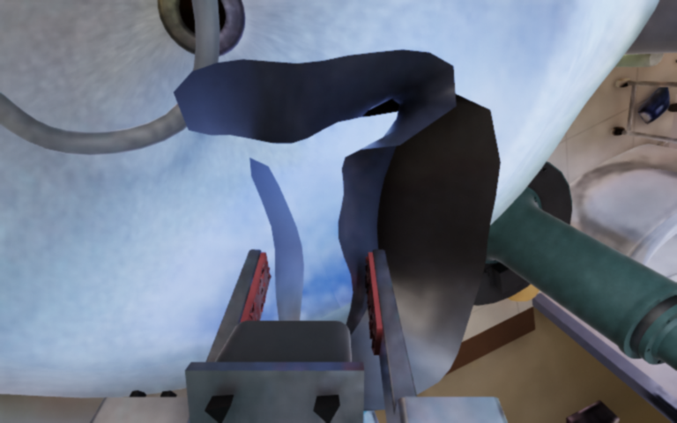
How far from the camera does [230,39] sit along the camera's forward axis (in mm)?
259

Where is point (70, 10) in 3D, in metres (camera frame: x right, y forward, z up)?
(-0.186, 0.221, 0.140)

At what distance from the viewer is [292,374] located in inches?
1.89

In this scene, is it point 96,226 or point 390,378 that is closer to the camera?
point 390,378

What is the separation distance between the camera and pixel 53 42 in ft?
0.73

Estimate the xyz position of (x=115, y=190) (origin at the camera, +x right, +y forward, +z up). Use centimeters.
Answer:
(-18.2, 25.9, 1.7)

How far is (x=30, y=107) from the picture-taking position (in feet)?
0.73

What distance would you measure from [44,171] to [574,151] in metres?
1.50

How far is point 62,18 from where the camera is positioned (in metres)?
0.22

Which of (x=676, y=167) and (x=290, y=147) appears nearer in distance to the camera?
(x=290, y=147)

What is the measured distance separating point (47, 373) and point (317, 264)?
0.19 m

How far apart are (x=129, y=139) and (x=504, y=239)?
82.8 cm

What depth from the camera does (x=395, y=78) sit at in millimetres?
118

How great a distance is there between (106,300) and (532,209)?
0.88 metres

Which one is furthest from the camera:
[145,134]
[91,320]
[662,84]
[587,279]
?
[662,84]

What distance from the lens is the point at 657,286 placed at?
54.5cm

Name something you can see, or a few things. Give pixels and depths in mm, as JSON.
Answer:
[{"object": "storage cart", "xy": [624, 81], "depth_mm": 1102}, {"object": "dark blue pack", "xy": [657, 101], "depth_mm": 1163}]

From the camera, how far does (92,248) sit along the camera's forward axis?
0.806 ft
